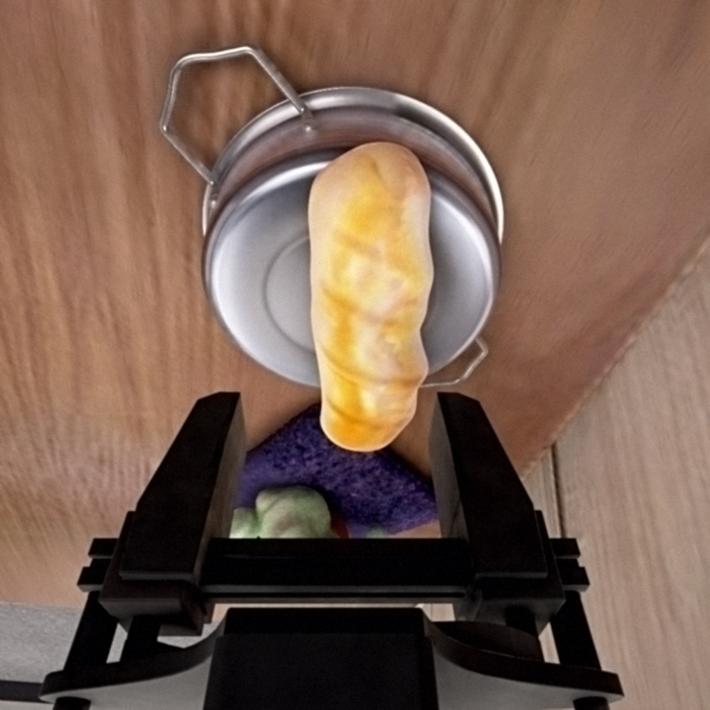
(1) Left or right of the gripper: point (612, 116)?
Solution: Right.
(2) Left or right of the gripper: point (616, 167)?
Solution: Right.
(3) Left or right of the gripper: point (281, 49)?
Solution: Left.
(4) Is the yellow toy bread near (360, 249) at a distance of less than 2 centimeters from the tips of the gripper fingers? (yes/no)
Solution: No.
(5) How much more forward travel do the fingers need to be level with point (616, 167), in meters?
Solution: Roughly 0.064 meters.
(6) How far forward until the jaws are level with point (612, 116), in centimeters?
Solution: Roughly 6.4 centimeters.
